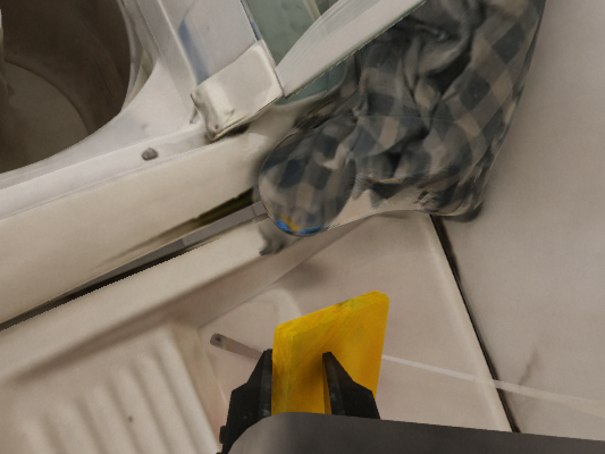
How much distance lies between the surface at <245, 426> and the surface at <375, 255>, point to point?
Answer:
13.8 inches
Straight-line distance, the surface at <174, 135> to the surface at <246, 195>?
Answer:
2.7 inches
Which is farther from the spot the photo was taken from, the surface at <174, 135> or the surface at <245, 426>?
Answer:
the surface at <174, 135>
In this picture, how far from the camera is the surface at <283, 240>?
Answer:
13.2 inches
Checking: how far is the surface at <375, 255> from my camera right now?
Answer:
17.4 inches
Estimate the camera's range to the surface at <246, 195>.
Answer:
11.3 inches
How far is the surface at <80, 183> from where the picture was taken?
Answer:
8.9 inches
